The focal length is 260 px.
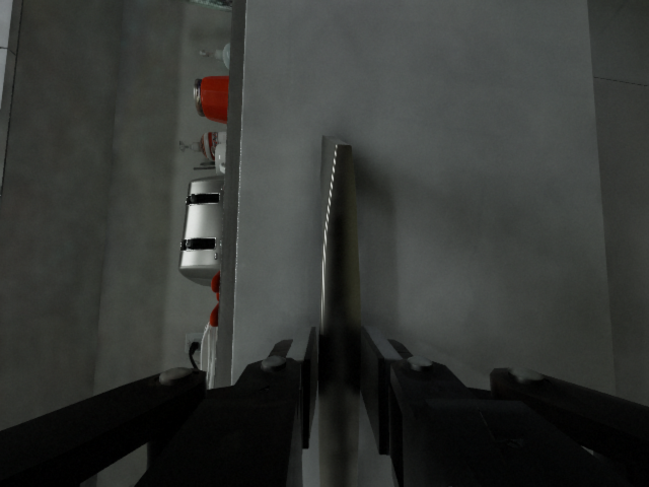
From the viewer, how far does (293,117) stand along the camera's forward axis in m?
0.118

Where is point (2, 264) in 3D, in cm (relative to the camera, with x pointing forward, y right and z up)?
(53.8, -65.8, -4.2)

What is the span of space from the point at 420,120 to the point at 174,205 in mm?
953

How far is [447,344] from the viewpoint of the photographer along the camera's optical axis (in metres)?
0.123

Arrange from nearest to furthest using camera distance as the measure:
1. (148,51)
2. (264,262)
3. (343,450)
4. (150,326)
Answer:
1. (343,450)
2. (264,262)
3. (150,326)
4. (148,51)

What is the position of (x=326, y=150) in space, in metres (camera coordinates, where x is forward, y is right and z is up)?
(0.108, 0.001, 0.038)

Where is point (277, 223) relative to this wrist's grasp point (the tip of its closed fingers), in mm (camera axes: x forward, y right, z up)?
(14, -25, 51)

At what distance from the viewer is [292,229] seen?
0.376 ft

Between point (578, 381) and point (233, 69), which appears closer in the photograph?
point (578, 381)

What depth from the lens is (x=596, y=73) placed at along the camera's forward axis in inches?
16.69

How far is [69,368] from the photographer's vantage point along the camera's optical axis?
72.0cm

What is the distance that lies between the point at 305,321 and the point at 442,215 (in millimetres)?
82

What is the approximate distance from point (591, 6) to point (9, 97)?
109.8 centimetres

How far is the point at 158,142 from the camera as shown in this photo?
0.905 metres

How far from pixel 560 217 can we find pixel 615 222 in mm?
418

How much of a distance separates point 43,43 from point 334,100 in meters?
0.919

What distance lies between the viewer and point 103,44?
0.824 metres

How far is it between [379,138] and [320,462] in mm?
130

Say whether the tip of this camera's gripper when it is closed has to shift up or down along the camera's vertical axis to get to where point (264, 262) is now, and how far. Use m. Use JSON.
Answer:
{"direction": "up", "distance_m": 0.034}

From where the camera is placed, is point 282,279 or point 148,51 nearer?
point 282,279

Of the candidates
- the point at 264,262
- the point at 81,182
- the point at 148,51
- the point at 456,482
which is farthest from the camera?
the point at 148,51

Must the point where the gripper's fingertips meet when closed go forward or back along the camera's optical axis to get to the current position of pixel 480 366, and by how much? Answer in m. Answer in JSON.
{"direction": "forward", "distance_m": 0.026}

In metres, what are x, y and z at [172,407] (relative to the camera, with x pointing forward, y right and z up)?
(0.044, -0.026, -0.028)

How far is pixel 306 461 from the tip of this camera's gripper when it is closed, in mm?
49

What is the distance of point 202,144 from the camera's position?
81.1 cm

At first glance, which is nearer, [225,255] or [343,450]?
[343,450]

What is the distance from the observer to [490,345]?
12.7 cm
